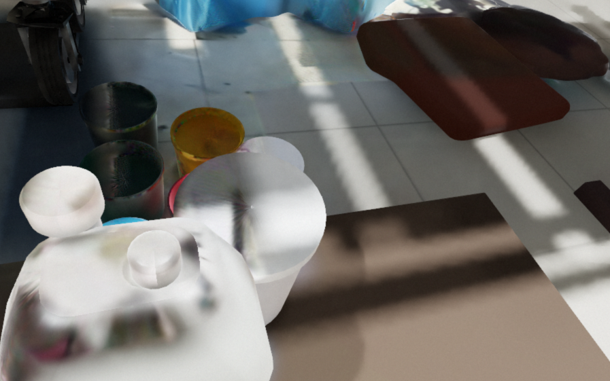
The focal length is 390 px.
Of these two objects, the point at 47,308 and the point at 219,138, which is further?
the point at 219,138

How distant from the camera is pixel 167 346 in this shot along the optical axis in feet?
0.416

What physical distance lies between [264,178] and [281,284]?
0.080 meters

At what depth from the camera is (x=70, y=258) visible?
123 mm

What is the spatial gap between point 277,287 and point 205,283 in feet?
0.517

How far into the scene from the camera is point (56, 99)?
72.5cm

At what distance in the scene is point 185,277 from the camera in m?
0.128

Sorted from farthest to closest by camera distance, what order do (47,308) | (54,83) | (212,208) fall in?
1. (54,83)
2. (212,208)
3. (47,308)

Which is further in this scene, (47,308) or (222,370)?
(222,370)

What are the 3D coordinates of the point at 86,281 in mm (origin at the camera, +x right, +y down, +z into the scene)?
(-69, 29, 120)

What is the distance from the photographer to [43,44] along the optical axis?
66.4 cm

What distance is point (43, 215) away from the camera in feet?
0.390

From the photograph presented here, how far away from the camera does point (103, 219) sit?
62.2cm

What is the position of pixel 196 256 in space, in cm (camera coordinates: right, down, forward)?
(-3.8, 2.3, 13.4)

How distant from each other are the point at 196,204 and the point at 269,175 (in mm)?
61

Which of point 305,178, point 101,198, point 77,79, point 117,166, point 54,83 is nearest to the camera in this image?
point 101,198

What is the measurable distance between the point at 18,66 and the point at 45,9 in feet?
0.834

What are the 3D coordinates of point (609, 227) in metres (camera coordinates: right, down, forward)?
(0.661, 0.081, 0.878)

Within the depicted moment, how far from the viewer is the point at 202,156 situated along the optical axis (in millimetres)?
669

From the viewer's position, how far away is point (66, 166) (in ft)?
0.433

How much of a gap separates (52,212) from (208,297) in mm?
57

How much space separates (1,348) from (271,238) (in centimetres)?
15.7

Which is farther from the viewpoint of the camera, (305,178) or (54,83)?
(54,83)
